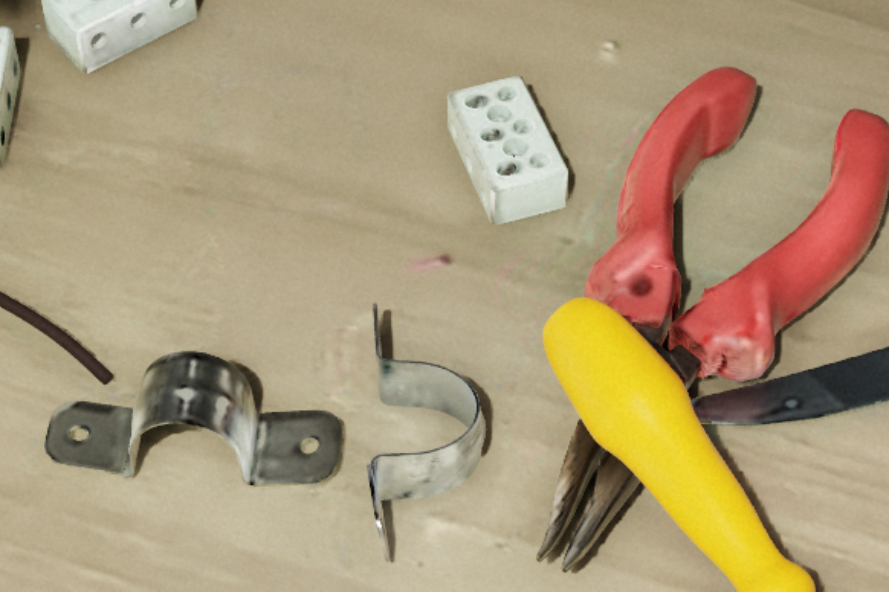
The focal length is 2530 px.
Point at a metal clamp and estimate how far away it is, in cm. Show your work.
Pixel: (173, 377)
Endpoints: (58, 407), (341, 426)
Size in the image = √((341 - 58)² + (426 - 407)²) = 284 px
Real size ≈ 6.9 cm
Depth = focal length · real size / size in the image = 2530 · 6.9 / 284 = 61.5 cm
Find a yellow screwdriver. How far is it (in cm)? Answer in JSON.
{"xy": [604, 392], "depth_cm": 56.6}
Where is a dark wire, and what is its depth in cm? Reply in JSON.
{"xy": [2, 302], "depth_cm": 63.1}
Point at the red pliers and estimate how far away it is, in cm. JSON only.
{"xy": [793, 266], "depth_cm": 61.1}
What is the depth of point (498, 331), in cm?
62.7
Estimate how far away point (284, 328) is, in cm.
63.1
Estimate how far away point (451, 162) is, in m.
0.667
